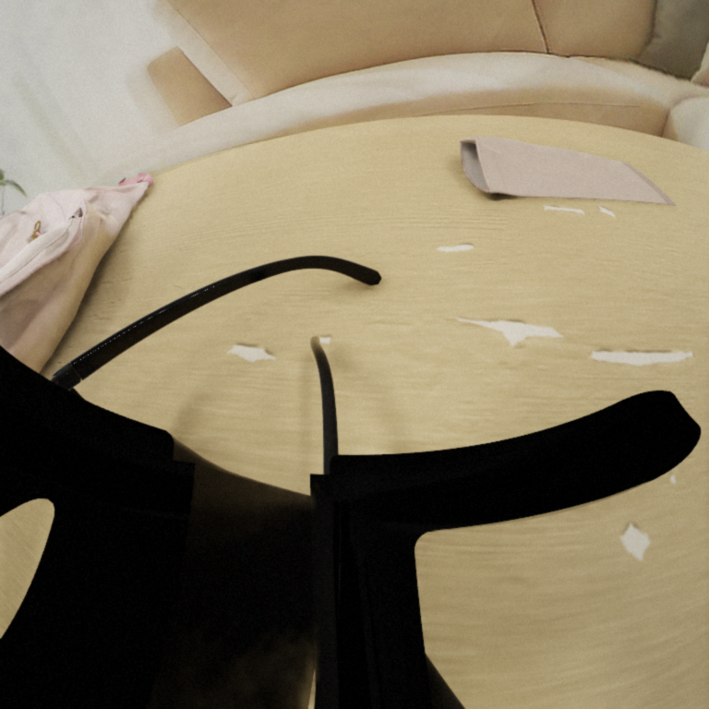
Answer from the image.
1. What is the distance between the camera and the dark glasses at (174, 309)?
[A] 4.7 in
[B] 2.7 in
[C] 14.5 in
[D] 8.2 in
A
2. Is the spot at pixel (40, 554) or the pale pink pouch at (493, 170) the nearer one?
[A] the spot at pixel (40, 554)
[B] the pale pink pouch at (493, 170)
A
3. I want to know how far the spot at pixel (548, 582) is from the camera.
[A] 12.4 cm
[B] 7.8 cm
B
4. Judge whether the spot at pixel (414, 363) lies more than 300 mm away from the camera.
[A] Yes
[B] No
B
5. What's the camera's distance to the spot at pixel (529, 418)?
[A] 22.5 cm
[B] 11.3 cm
B
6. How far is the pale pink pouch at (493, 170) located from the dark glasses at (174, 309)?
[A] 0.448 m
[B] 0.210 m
B
